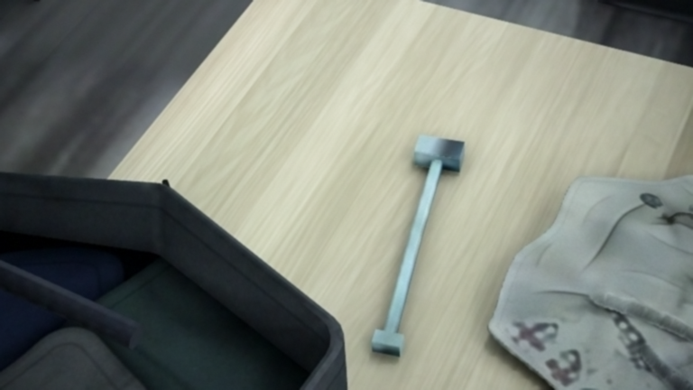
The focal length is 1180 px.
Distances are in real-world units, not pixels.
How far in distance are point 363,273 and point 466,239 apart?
3.92 inches

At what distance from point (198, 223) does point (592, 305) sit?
40.5cm

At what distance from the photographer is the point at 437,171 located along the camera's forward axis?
43.35 inches

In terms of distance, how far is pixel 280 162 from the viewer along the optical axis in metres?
1.143

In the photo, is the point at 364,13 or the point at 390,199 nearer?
the point at 390,199

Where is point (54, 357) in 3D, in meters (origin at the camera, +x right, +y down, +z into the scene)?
(-0.172, 0.095, 0.693)

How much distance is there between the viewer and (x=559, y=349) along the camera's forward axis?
3.141ft

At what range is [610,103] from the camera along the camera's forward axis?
1.168 metres

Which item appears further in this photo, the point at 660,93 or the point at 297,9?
the point at 297,9

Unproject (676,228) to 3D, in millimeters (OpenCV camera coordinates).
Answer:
(284, 29, 1013)

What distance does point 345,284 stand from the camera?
1036 mm

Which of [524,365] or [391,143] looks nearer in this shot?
[524,365]

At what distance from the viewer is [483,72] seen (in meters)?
1.211

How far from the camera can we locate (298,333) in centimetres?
66.1

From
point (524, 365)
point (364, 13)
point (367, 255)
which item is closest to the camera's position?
point (524, 365)

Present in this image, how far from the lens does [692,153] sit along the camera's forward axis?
3.658 feet

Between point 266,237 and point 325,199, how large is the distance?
0.070 meters

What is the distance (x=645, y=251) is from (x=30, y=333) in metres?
0.531

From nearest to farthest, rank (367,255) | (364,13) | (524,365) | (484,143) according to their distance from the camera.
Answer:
(524,365) < (367,255) < (484,143) < (364,13)

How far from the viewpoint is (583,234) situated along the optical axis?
1010 mm

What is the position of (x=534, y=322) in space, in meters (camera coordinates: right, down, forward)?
(0.155, 0.105, 0.969)

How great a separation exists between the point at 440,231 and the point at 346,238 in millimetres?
86

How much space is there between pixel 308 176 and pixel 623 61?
35.2cm
